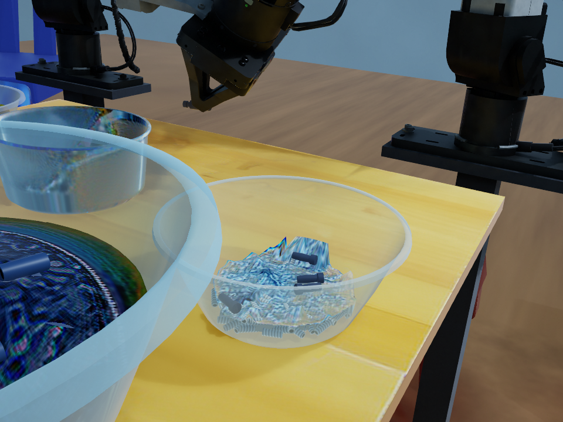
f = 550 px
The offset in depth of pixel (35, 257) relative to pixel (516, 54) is -10.0in.
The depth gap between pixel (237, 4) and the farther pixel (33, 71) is 18.4in.
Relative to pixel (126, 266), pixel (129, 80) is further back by 21.7in.
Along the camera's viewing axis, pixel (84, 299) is 9.7in out.
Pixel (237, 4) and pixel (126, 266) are 8.9in apart.
